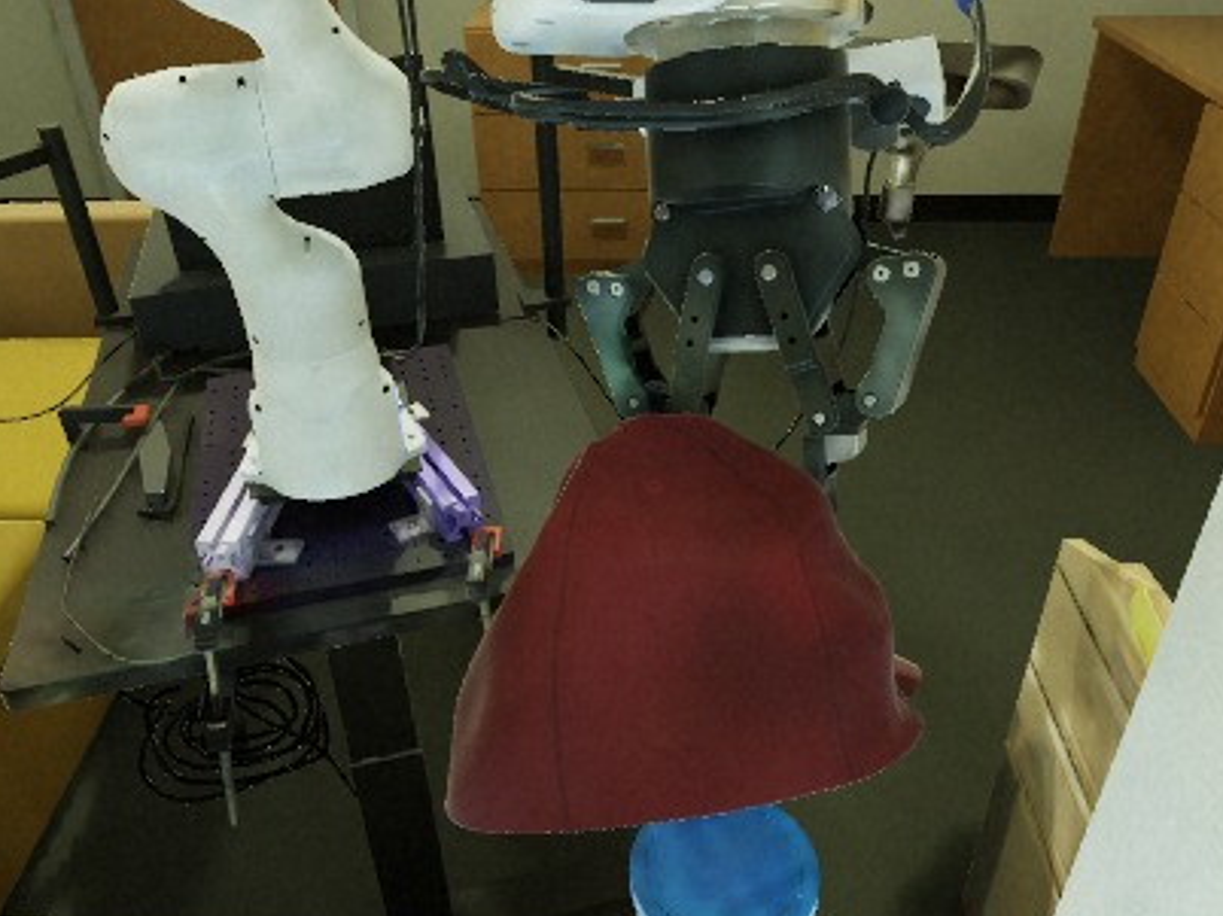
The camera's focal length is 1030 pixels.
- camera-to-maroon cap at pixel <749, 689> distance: 30.3 cm.
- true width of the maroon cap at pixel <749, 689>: 13.6 cm.
